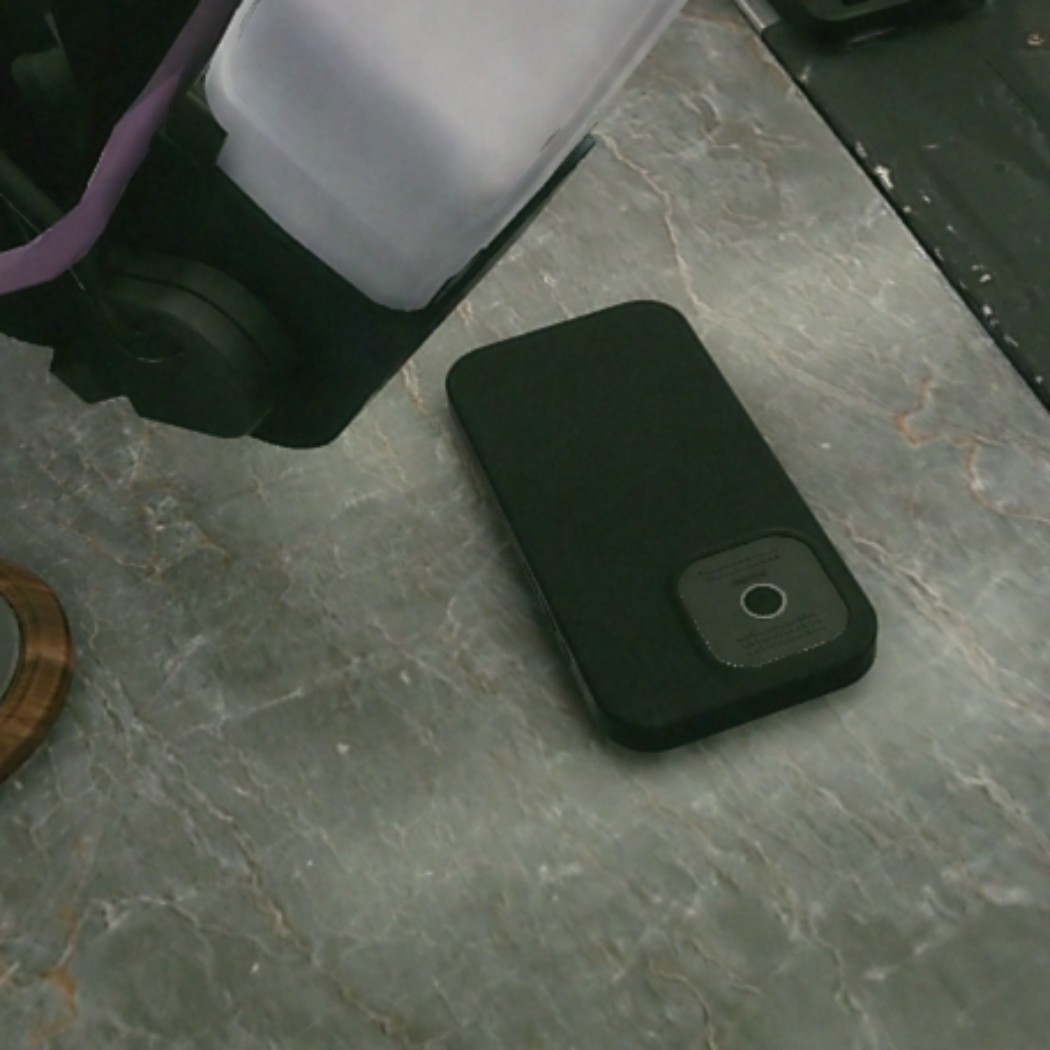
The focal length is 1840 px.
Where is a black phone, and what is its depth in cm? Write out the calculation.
Position in the image: (601, 492)
Edges: (528, 581), (779, 461)
Size in the image = sqrt((779 - 528)^2 + (581 - 461)^2) = 278 px
Actual size: about 7.8 cm
Depth = focal length * actual size / size in the image = 1840 * 7.8 / 278 = 51.6 cm
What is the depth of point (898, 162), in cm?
60.9
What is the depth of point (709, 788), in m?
0.45
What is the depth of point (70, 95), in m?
0.34
